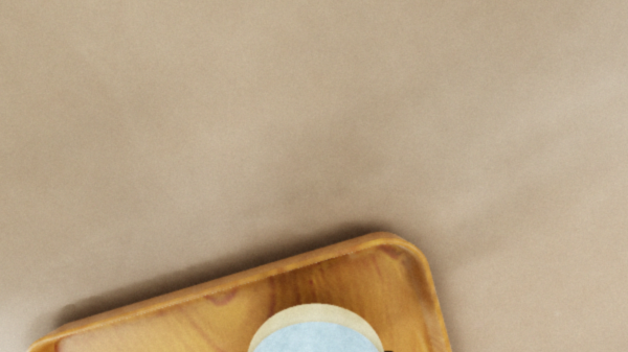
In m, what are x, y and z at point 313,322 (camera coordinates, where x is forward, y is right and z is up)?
(0.148, 0.000, -0.062)

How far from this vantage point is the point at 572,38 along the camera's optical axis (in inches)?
5.77

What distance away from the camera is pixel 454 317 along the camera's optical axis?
0.639ft

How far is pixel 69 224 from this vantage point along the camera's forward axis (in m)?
0.175

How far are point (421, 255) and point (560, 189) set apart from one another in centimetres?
7.6

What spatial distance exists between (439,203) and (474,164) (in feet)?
0.081

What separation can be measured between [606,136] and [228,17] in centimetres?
17.7

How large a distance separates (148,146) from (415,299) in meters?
0.153

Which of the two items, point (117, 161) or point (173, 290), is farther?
point (173, 290)

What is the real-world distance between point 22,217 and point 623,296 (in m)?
0.317

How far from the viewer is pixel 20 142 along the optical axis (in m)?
0.160

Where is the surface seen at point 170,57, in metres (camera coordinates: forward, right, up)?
(0.148, -0.061, 0.050)

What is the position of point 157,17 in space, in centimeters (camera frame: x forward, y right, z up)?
(14.3, -6.4, 6.5)

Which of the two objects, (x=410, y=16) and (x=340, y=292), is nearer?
(x=410, y=16)

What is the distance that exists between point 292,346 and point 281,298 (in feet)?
0.148

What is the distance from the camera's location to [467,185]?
169mm

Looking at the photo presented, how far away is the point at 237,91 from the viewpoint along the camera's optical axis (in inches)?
6.03

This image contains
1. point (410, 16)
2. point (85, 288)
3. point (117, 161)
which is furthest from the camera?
point (85, 288)

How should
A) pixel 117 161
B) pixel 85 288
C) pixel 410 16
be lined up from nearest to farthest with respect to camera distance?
1. pixel 410 16
2. pixel 117 161
3. pixel 85 288

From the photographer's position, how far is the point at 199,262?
0.598ft

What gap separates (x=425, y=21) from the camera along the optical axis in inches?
5.67

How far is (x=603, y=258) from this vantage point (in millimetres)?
183

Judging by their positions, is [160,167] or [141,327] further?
[141,327]
